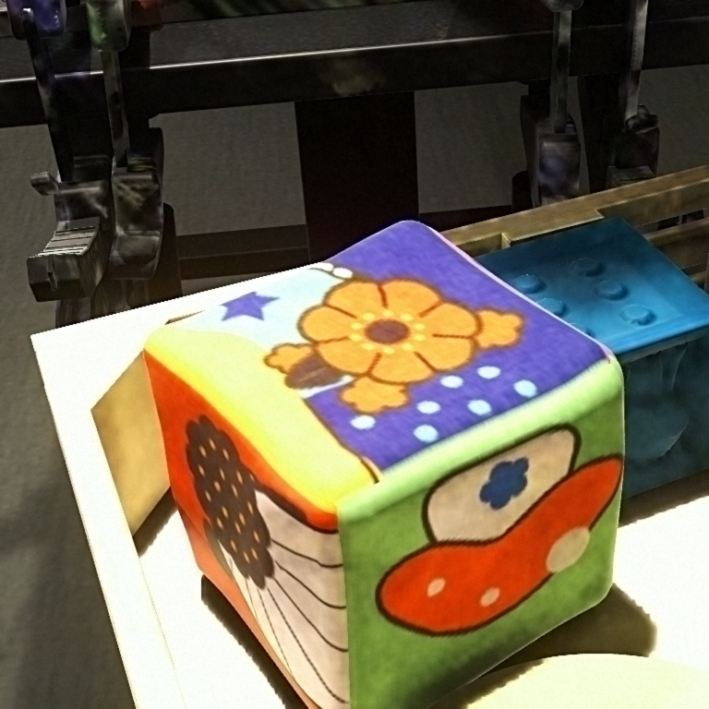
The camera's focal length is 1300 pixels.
Work out which of the point at (55, 25) and the large colourful block at (448, 520) is closer to the camera.
Answer: the large colourful block at (448, 520)
Depth estimate for the point at (524, 266), please. Roughly is fine.
Answer: 14 in
depth from camera for the point at (40, 304)
Roughly is fine.
Answer: 71 in
Depth-wise, the point at (325, 526) or the point at (177, 106): which comes first?
Answer: the point at (325, 526)
What distance is the point at (17, 264) from the camera at? Roughly is fine.
Answer: 74 in
What's the length of the vector from the large colourful block at (448, 520) to the point at (17, 264)? Roughly is fine.
Answer: 67 in
